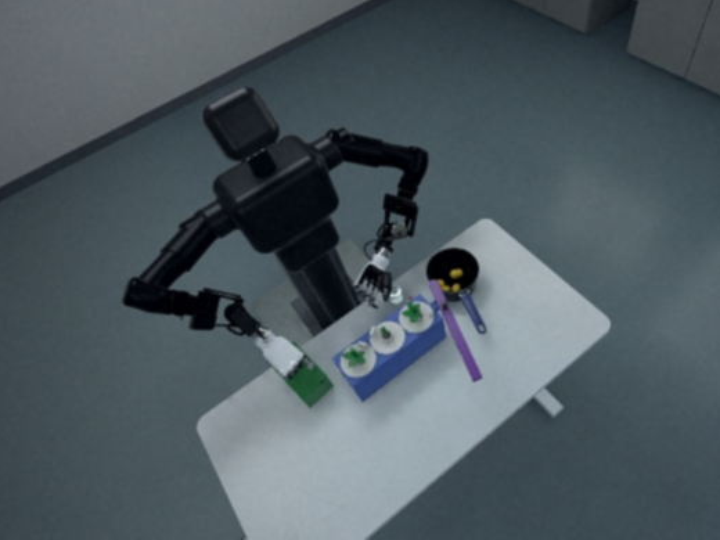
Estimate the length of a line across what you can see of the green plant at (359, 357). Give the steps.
Real size ≈ 10.3 cm
Edge pixels: (344, 373), (370, 347)
Size in the image = √((370 - 344)² + (373 - 347)²) = 37 px
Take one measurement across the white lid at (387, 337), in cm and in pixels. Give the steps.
Real size ≈ 10.3 cm
Edge pixels: (371, 346), (402, 330)
Size in the image = √((402 - 371)² + (346 - 330)²) = 35 px
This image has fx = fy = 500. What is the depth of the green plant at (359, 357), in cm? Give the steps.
Depth = focal length × real size / size in the image = 500 × 10.3 / 37 = 139.2 cm
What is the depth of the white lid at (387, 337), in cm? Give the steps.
Depth = focal length × real size / size in the image = 500 × 10.3 / 35 = 147.1 cm
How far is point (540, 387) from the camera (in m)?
1.452
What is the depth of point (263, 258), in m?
2.830
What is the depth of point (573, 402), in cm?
214.6
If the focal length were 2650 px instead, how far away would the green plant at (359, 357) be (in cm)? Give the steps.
Depth = focal length × real size / size in the image = 2650 × 10.3 / 37 = 737.7 cm
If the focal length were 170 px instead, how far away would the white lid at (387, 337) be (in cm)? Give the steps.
Depth = focal length × real size / size in the image = 170 × 10.3 / 35 = 50.0 cm
